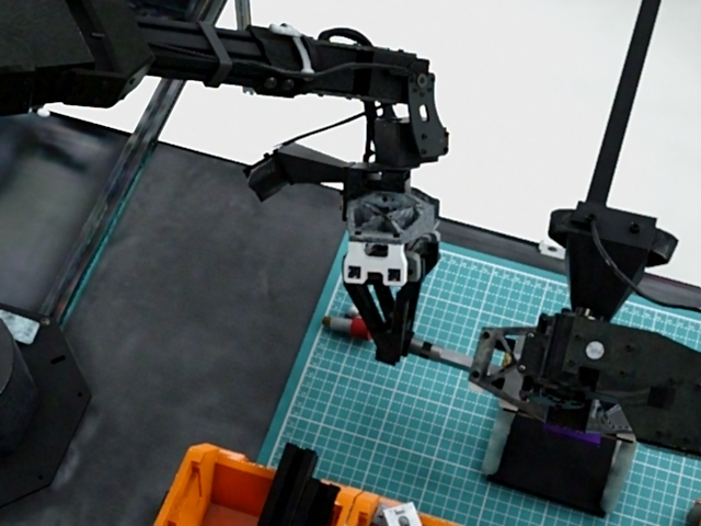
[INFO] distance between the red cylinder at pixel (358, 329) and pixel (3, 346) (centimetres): 30.1
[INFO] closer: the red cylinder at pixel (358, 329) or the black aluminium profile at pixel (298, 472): black aluminium profile
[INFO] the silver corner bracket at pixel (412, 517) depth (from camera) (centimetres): 82.8
